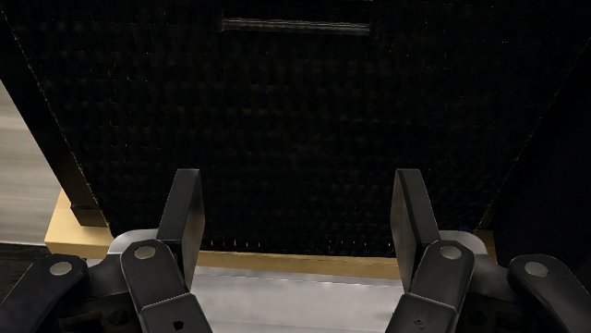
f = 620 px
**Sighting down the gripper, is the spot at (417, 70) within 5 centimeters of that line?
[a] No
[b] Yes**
a

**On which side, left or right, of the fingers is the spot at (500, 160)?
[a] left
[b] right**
b

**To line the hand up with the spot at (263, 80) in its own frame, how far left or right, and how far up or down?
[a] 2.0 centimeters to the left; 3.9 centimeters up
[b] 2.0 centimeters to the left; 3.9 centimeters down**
b

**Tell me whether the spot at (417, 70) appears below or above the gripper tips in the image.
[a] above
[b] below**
a

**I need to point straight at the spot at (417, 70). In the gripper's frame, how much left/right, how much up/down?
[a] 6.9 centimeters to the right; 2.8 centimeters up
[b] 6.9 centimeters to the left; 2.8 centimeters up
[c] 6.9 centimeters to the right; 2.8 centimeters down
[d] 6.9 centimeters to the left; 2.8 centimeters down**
c

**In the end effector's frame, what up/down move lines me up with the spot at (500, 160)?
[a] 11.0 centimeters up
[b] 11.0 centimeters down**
b

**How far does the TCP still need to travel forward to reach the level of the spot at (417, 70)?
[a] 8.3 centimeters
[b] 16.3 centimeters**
b

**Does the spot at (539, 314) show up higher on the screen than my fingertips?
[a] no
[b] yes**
a

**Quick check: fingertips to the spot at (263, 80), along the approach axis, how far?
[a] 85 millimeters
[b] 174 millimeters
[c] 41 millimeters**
b

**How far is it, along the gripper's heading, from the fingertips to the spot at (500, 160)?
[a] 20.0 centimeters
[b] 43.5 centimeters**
a

